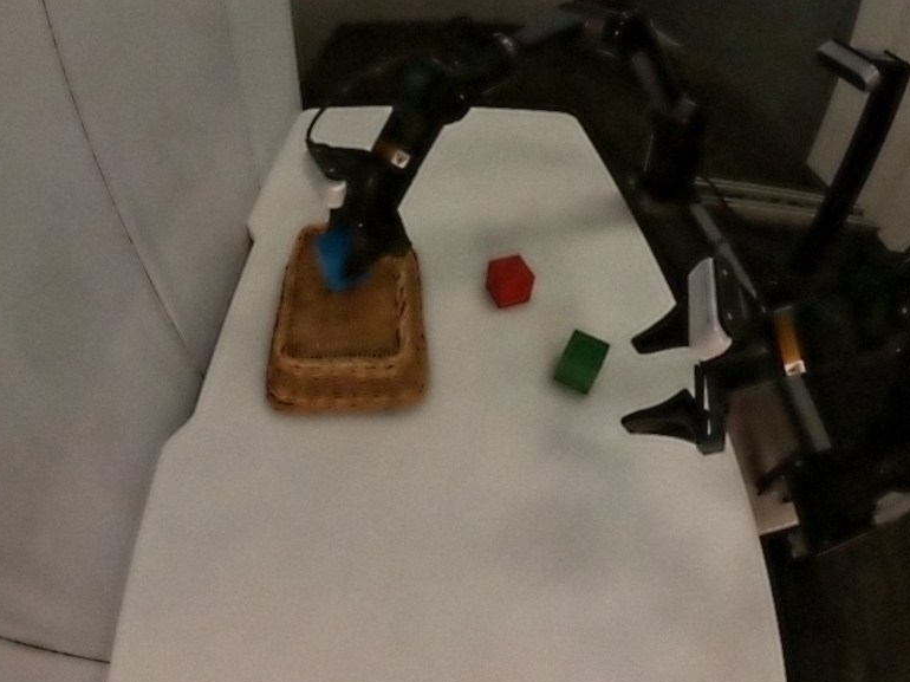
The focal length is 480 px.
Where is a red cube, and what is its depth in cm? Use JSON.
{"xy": [514, 278], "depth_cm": 62.6}
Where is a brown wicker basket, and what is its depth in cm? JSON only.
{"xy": [361, 304], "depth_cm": 57.6}
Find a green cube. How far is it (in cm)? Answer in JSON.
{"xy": [590, 350], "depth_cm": 53.8}
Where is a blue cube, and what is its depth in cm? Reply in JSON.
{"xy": [336, 249], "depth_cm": 54.2}
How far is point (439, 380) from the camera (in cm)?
57.4
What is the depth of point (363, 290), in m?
0.593
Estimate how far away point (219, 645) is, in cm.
34.8
